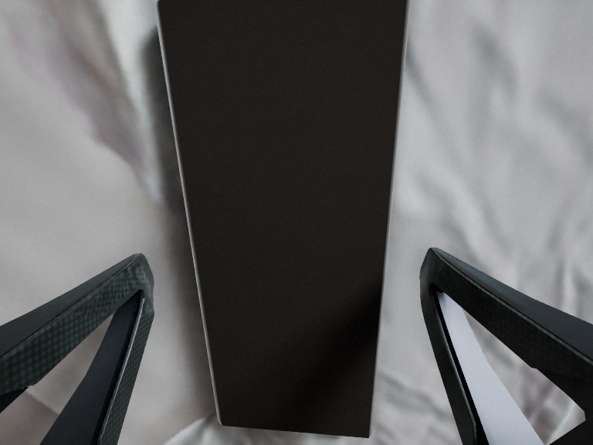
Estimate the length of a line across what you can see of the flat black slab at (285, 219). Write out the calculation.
Physical size ≈ 7.1 cm
Endpoints: (186, 219), (391, 219)
Size in pixels = 391 − 186 = 205 px
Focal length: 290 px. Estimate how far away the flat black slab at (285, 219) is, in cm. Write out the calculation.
Depth = focal length × physical size ÷ size in pixels = 290 × 7.1 ÷ 205 = 10.0 cm
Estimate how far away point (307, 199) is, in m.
0.101
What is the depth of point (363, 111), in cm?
9.3
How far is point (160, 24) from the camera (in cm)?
8.4
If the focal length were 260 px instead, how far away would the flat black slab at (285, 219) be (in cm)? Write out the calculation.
Depth = focal length × physical size ÷ size in pixels = 260 × 7.1 ÷ 205 = 9.0 cm
